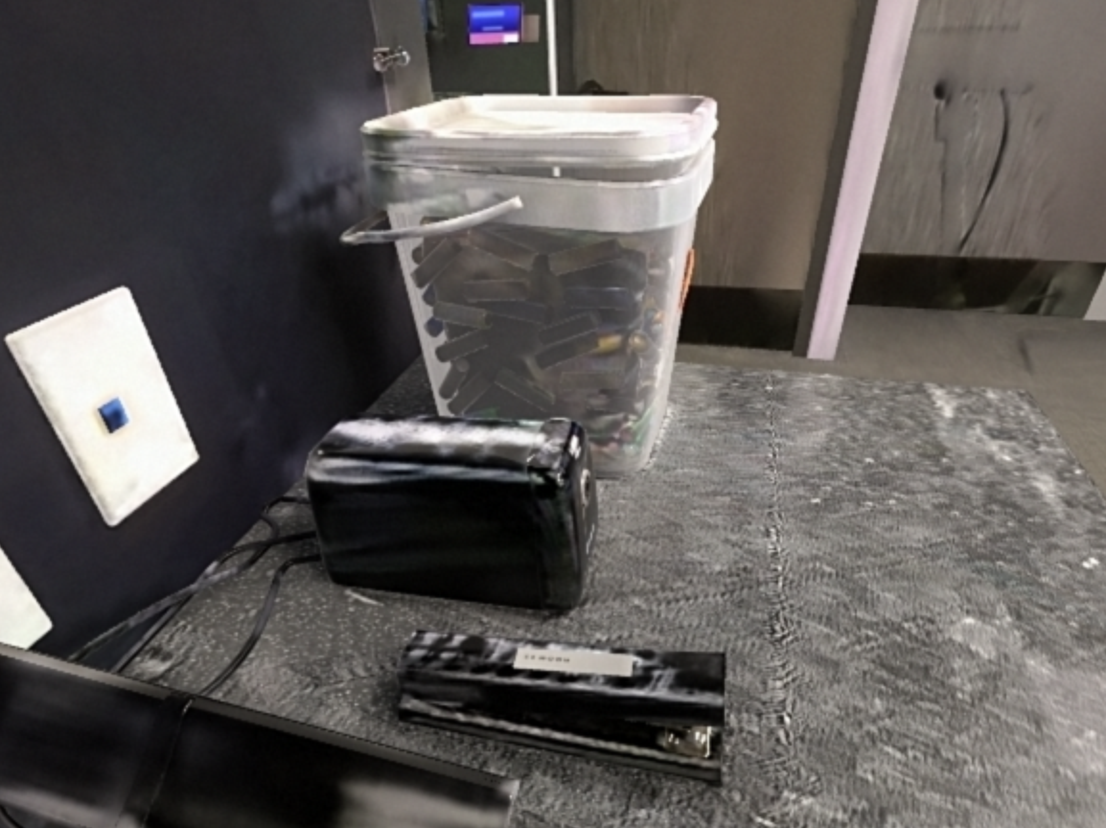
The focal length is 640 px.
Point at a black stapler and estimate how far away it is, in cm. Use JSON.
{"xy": [643, 700], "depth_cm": 29.0}
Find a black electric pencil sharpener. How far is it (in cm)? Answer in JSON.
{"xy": [413, 497], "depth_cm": 36.6}
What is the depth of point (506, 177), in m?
0.38
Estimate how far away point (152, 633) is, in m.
0.38
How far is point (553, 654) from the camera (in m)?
0.31
